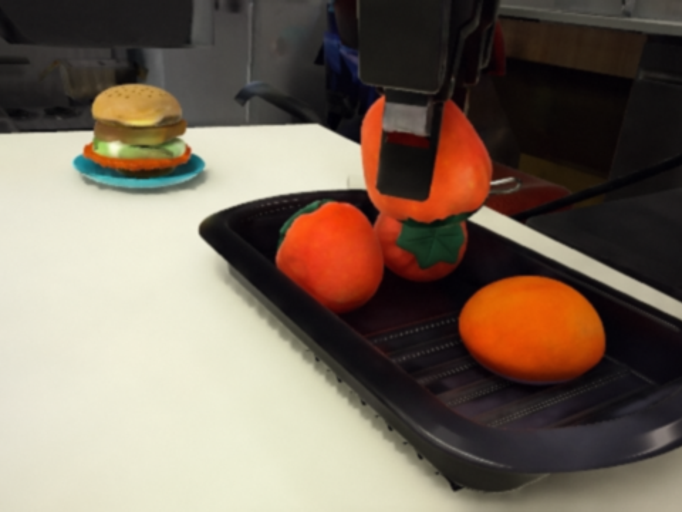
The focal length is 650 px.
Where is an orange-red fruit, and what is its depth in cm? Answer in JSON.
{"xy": [468, 172], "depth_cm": 24.7}
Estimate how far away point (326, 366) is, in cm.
28.3
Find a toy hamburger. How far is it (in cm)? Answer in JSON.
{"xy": [144, 135], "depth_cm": 47.2}
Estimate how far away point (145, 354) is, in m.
0.280
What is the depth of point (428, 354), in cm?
29.4
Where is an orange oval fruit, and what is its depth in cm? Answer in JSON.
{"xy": [543, 324], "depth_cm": 25.7}
